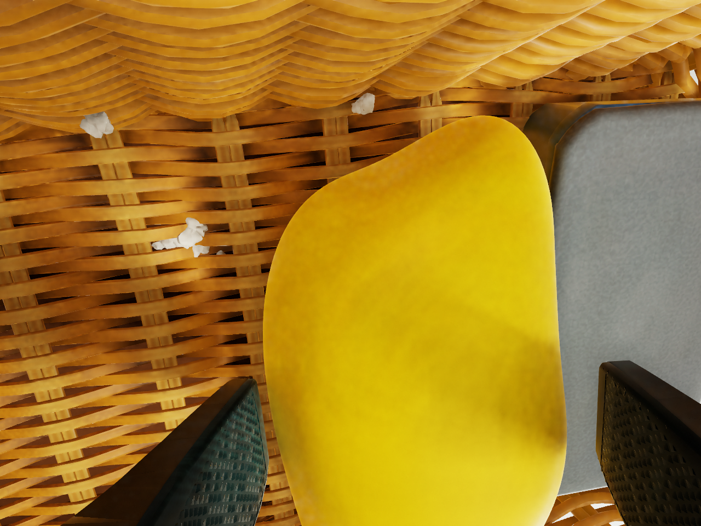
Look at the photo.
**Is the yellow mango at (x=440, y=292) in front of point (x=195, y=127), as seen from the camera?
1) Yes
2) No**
1

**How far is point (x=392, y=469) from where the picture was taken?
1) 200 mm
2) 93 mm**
2

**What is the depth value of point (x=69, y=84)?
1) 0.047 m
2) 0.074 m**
2

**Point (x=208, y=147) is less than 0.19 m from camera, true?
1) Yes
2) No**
1

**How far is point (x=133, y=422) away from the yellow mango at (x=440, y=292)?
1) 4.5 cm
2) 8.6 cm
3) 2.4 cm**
2

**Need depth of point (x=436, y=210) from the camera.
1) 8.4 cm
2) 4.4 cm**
1

